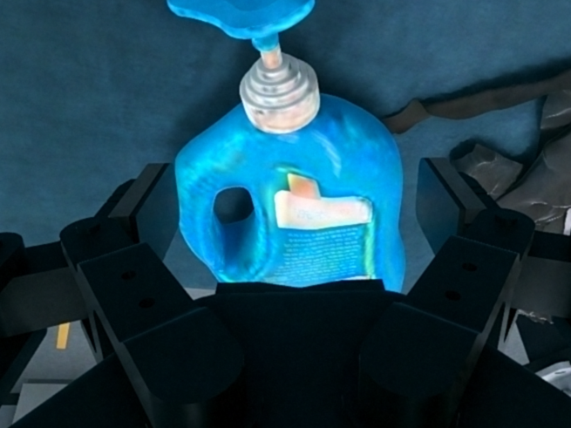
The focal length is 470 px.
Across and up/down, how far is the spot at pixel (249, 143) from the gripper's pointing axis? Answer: Left by 2.2cm, down by 1.1cm
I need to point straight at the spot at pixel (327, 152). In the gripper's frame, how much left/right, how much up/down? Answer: Right by 1.5cm, down by 1.5cm
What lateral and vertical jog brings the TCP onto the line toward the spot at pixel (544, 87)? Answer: Right by 12.8cm, up by 0.8cm
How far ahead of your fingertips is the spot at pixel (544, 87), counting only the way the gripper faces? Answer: 9.9cm
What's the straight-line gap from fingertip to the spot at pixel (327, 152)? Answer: 7.1cm
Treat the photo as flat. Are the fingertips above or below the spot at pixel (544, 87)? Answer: Below
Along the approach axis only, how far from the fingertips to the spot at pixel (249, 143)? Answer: 7.1cm
